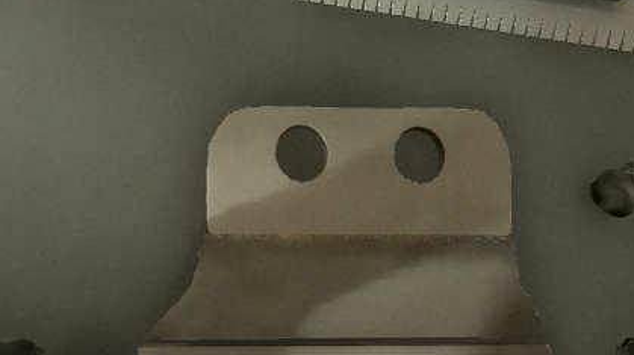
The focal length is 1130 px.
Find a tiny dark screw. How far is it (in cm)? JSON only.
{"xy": [619, 203], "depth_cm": 9.9}
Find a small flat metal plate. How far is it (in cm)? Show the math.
Location: (453, 257)
Edge pixels: (343, 107), (345, 338)
Span in pixels = sqrt((345 - 343)^2 + (338 - 107)^2) = 231 px
Actual span: about 2.0 cm
Depth = focal length * actual span / span in pixels = 1130 * 2.0 / 231 = 9.8 cm
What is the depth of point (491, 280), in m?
0.10
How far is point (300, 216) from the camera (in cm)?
9.9
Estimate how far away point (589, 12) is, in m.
0.10
